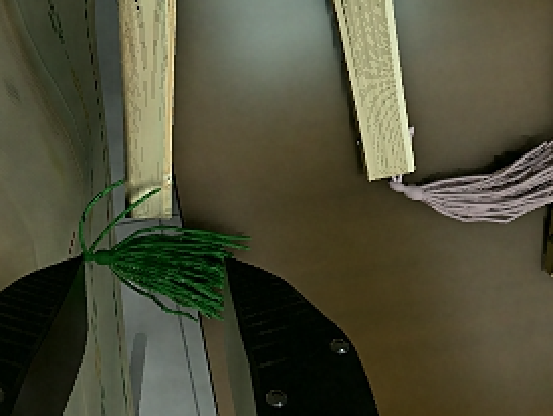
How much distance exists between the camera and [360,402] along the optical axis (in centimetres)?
12.4

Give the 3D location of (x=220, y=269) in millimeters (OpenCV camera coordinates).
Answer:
(-24, 24, 258)

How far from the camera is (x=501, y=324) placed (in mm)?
300

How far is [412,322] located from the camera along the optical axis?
29.3 cm

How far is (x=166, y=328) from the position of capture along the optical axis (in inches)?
43.93

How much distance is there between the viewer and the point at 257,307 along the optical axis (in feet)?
0.495

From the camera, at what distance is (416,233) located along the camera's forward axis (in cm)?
27.9

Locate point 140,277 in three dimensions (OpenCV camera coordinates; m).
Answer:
(-0.058, 0.028, 0.255)

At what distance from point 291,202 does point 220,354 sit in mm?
77

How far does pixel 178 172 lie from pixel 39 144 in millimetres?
80

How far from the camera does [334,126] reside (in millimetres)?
256

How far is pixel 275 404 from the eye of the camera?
0.397 ft

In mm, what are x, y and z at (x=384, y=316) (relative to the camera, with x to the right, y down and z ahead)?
(45, 45, 291)

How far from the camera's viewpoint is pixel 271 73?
0.803 ft
